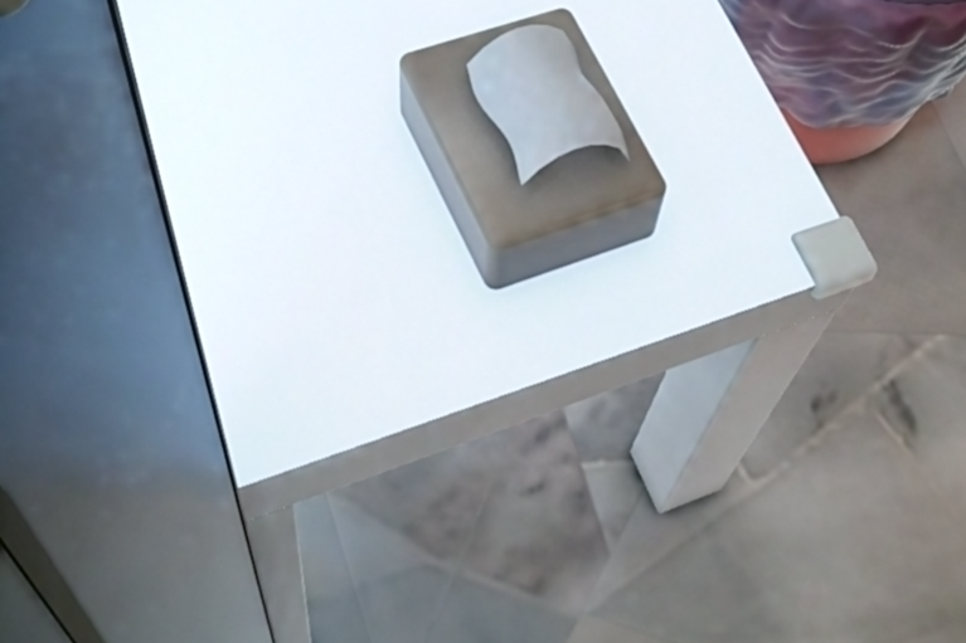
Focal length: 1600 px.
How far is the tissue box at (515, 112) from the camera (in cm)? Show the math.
Actual size ≈ 11.8 cm
Edge pixels: (476, 31), (587, 259)
Size in pixels = √((587 − 476)² + (259 − 31)²) = 254 px
Depth = focal length × actual size / size in pixels = 1600 × 11.8 / 254 = 74.3 cm
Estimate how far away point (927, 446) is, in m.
1.114
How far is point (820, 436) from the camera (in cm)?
110.5
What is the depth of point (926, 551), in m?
1.078
